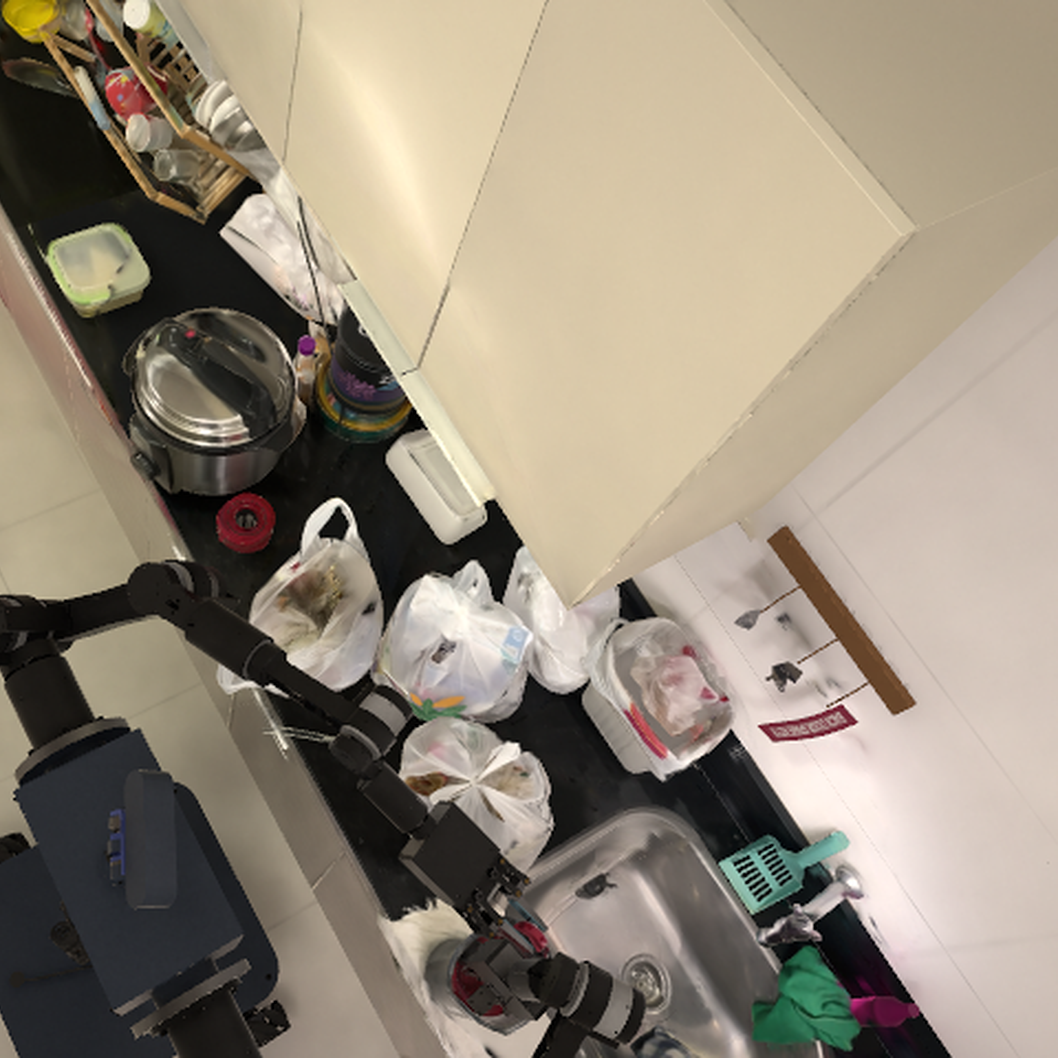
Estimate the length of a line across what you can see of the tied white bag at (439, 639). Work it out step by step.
Real span ≈ 26.0 cm
Opposite edges: (404, 593), (500, 720)
Span in the image = √((500 − 404)² + (720 − 593)²) = 159 px
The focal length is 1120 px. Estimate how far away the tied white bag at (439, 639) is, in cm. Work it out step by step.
Depth = focal length × real span / span in the image = 1120 × 26.0 / 159 = 183.1 cm
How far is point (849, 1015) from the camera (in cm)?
168.0
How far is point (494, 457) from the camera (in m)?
1.370
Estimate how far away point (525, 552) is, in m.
1.901
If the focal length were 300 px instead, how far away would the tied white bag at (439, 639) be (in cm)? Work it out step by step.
Depth = focal length × real span / span in the image = 300 × 26.0 / 159 = 49.1 cm
